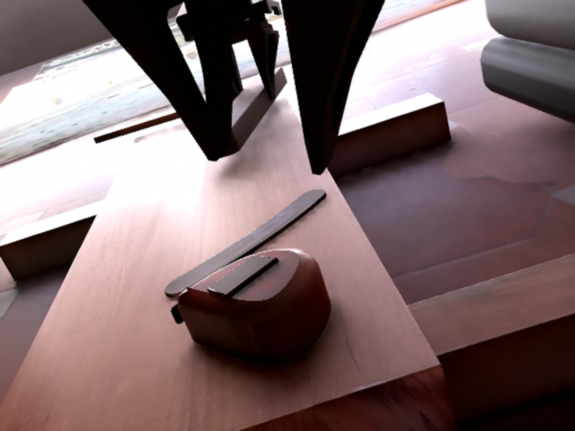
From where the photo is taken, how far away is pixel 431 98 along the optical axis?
0.736 meters

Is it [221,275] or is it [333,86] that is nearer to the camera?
[333,86]

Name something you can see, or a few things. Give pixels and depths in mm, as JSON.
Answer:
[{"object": "long flat strip", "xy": [261, 233], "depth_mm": 382}, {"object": "wooden beam", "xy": [426, 112], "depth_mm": 714}, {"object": "red tape measure", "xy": [257, 320], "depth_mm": 251}]

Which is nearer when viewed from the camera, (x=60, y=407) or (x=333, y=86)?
(x=333, y=86)

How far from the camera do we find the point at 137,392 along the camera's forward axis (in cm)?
27.2

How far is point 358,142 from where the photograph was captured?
2.364 feet

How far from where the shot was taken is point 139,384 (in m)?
0.277

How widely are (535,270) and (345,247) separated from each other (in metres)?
0.124

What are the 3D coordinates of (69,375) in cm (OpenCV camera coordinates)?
(-11.6, 8.5, 30.3)

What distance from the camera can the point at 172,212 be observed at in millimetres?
478

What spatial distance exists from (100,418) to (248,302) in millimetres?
88

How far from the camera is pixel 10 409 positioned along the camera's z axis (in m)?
0.292

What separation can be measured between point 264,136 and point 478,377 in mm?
351

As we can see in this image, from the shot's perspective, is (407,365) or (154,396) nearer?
(407,365)

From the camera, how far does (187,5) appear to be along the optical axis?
212 millimetres

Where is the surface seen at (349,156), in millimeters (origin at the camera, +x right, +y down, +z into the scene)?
(80, -75, 727)

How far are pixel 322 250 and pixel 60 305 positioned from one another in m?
0.182

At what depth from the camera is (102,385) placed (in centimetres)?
28.5
